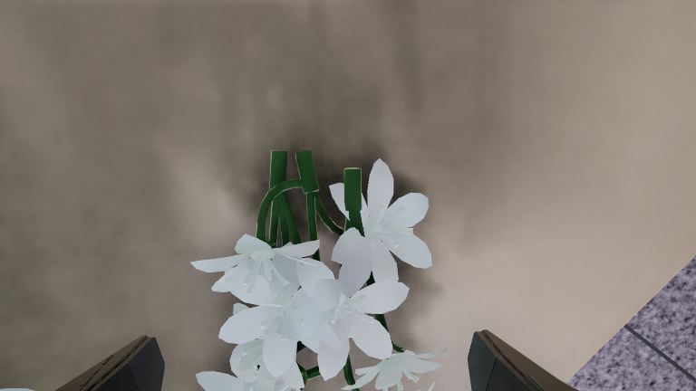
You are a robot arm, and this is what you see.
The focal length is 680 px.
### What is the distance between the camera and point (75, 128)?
approx. 16 centimetres

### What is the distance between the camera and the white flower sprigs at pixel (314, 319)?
approx. 14 centimetres

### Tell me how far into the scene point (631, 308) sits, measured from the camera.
approx. 17 centimetres

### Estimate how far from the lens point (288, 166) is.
approx. 16 centimetres

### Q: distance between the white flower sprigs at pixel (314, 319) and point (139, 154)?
approx. 6 centimetres

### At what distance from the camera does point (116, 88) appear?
approx. 15 centimetres

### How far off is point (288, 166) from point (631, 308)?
approx. 9 centimetres

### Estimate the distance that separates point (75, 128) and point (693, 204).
approx. 15 centimetres

